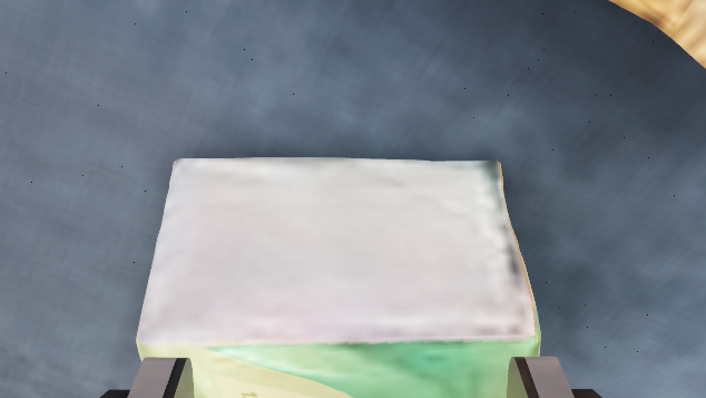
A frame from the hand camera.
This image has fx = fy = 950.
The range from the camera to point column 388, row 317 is 221 millimetres.
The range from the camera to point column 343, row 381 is 226 millimetres.
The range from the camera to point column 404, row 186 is 259 millimetres.
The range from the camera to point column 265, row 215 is 250 millimetres.
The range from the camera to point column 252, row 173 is 264 millimetres.
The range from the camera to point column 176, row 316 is 222 millimetres.
